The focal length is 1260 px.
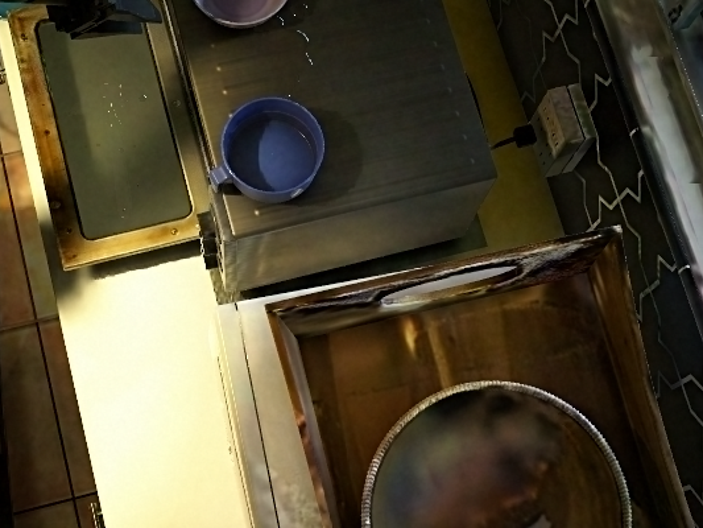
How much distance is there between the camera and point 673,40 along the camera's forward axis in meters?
1.34

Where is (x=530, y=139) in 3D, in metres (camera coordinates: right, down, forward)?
(0.216, -0.150, 1.527)

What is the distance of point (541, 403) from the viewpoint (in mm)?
1199

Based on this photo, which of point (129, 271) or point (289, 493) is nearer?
point (289, 493)

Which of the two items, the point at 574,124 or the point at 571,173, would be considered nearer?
the point at 574,124

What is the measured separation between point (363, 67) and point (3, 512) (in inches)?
50.06

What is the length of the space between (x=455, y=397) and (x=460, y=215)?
357 mm

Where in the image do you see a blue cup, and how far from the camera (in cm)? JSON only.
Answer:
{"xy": [263, 135], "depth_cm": 134.3}

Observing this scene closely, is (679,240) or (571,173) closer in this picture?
(679,240)

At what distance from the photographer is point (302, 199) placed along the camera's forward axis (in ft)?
4.43

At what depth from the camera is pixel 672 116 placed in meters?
1.33

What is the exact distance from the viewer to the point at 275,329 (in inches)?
47.10

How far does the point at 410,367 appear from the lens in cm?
125.4

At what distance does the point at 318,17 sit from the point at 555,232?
44.3cm

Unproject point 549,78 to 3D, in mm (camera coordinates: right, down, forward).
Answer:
(242, -227, 1552)

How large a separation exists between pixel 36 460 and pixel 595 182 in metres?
1.37

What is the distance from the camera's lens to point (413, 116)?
1.39m

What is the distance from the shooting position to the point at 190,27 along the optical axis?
4.581ft
